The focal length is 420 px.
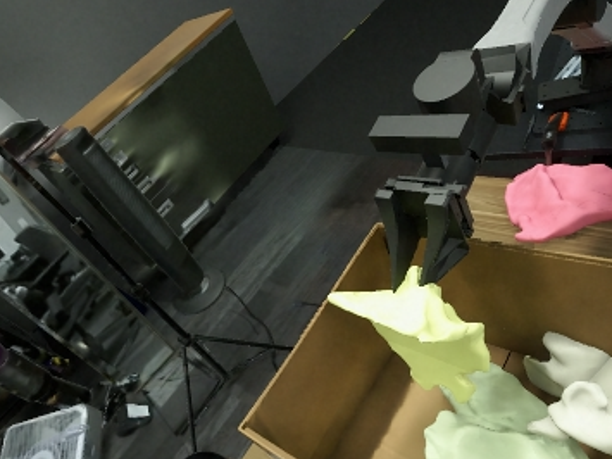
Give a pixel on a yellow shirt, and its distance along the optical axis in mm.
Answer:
(462, 354), 497 mm

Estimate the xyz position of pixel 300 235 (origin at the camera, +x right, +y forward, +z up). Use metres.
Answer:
(-0.054, 2.197, -0.053)

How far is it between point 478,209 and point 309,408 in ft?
1.949

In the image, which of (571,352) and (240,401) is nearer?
(571,352)

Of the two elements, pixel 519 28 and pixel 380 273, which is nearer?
pixel 519 28

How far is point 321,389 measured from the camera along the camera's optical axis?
59.1 centimetres

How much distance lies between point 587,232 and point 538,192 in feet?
0.353

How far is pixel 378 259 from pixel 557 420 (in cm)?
29.7

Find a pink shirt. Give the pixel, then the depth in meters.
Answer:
(530,202), 0.884 meters

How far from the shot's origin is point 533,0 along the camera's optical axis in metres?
0.558

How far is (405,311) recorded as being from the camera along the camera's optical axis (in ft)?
1.490

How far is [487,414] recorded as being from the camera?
59.1 centimetres

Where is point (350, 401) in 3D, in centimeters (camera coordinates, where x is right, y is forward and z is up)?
(6.8, 67.7, -29.1)

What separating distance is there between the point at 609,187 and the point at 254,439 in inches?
30.58

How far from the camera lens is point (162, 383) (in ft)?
5.873

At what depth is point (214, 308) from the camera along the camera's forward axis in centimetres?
203.5

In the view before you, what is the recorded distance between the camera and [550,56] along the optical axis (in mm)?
1174

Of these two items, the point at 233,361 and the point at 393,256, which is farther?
the point at 233,361

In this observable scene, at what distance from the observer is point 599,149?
89.6cm
